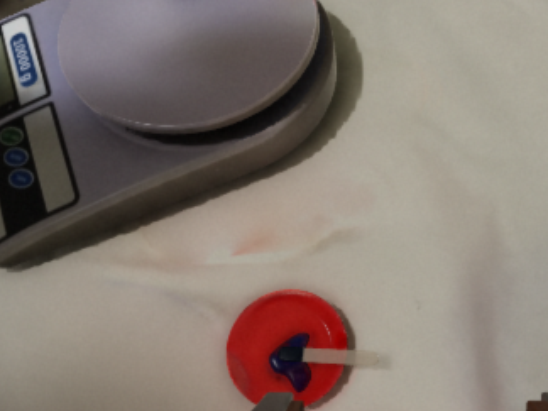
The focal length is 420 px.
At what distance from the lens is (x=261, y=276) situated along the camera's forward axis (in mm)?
229

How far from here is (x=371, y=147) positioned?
0.254m

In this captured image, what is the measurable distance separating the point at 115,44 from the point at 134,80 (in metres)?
0.028

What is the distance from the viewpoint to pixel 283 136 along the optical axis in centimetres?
24.6

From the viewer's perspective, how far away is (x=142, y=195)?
9.67 inches

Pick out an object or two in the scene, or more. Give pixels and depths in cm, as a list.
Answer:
- blue tipped stirring stick [337,356]: 19.1 cm
- lilac kitchen scale [234,68]: 24.7 cm

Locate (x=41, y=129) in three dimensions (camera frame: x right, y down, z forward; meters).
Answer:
(-0.121, -0.037, 0.278)

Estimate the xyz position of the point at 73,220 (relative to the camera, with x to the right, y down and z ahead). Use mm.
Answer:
(-97, 11, 246)

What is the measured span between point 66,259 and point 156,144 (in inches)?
3.16

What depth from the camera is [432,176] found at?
0.773 feet

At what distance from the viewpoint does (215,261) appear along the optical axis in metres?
0.239

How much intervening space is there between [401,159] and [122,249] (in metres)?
0.166

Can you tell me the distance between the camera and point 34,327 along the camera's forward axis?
0.798ft

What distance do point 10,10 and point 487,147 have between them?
1.106 ft

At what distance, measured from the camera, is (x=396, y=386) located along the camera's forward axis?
0.605 feet
